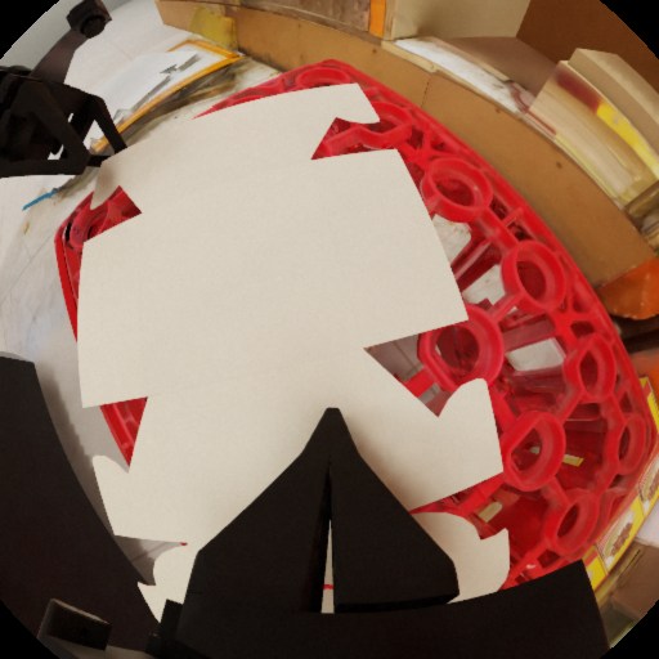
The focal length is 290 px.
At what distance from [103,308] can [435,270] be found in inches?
6.95

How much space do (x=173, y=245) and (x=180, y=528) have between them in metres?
0.14

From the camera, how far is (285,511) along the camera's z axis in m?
0.05

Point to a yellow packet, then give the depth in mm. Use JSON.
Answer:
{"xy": [202, 27], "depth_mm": 485}

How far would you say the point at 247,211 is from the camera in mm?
138

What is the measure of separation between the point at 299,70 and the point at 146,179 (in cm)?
15.0

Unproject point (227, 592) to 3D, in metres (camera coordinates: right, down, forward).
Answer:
(-0.015, 0.039, 0.029)

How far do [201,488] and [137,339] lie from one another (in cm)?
7.9

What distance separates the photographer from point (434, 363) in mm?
122

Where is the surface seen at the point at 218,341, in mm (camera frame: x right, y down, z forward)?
(-50, 5, 125)

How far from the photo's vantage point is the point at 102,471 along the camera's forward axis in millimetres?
111

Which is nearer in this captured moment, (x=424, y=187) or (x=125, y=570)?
(x=424, y=187)

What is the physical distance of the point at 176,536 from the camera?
105 millimetres

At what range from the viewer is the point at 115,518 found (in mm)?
106

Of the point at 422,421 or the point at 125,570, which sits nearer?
the point at 422,421

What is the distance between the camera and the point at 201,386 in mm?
121

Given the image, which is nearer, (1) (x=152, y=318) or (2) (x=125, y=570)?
(1) (x=152, y=318)

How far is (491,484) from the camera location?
0.392 feet
